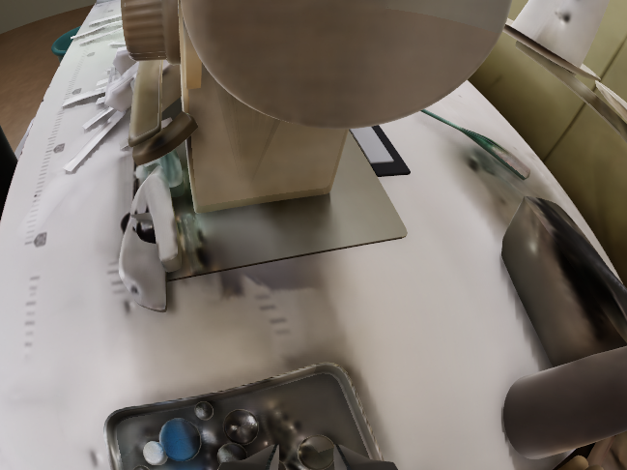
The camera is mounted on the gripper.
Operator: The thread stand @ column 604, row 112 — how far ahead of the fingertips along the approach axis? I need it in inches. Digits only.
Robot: 1.6
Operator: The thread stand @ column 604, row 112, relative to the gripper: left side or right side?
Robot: right
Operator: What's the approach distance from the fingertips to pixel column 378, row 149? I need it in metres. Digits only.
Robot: 0.144
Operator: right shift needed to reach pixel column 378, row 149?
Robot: Yes
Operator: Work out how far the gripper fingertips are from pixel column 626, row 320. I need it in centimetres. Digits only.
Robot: 19.5
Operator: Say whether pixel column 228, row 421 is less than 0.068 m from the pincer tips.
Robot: Yes
